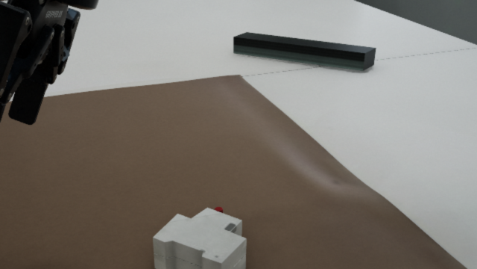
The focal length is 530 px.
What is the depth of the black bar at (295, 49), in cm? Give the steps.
True size ≈ 28.9 cm
Opposite edges: (233, 42), (374, 60)
Size in the image = √((374 - 233)² + (60 - 42)²) = 142 px
Depth = focal length × true size / size in the image = 530 × 28.9 / 142 = 107.9 cm
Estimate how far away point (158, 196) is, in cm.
60.2
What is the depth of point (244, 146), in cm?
71.3
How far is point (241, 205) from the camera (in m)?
0.590
